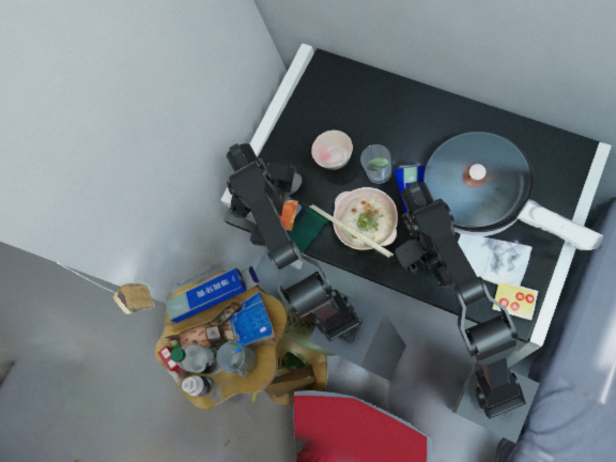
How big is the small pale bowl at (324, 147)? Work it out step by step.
Physical size: about 10.2 cm
Opposite edges: (323, 166), (341, 131)
Size in the image = sqrt((341 - 323)^2 + (166 - 131)^2) = 39 px
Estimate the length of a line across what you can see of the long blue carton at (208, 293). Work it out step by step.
Physical size: about 26.4 cm
Opposite edges: (167, 314), (255, 271)
Size in the image = sqrt((255 - 167)^2 + (314 - 271)^2) = 98 px
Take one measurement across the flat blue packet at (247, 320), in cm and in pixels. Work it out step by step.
Physical size: about 12.3 cm
Opposite edges: (241, 303), (256, 345)
Size in the image = sqrt((256 - 241)^2 + (345 - 303)^2) = 45 px
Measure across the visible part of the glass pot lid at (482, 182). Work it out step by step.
Physical size: about 23.8 cm
Opposite edges: (448, 140), (511, 218)
Size in the image = sqrt((511 - 448)^2 + (218 - 140)^2) = 100 px
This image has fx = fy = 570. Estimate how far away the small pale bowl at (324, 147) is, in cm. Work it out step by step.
Depth = focal length * physical size / size in the image = 570 * 10.2 / 39 = 149.1 cm
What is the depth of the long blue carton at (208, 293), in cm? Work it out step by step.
Depth = focal length * physical size / size in the image = 570 * 26.4 / 98 = 153.6 cm
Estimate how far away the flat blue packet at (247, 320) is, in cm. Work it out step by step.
Depth = focal length * physical size / size in the image = 570 * 12.3 / 45 = 155.8 cm
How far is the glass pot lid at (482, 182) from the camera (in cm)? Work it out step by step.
Depth = focal length * physical size / size in the image = 570 * 23.8 / 100 = 135.7 cm
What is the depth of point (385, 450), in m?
1.55
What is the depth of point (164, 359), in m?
1.54
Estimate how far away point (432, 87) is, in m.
1.52
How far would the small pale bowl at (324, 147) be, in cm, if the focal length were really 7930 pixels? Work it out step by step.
Depth = focal length * physical size / size in the image = 7930 * 10.2 / 39 = 2074.0 cm
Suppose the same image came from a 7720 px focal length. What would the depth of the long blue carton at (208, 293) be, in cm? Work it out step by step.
Depth = focal length * physical size / size in the image = 7720 * 26.4 / 98 = 2079.7 cm
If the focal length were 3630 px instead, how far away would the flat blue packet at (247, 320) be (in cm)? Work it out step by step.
Depth = focal length * physical size / size in the image = 3630 * 12.3 / 45 = 992.2 cm
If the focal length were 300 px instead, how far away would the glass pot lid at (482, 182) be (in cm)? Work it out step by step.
Depth = focal length * physical size / size in the image = 300 * 23.8 / 100 = 71.4 cm
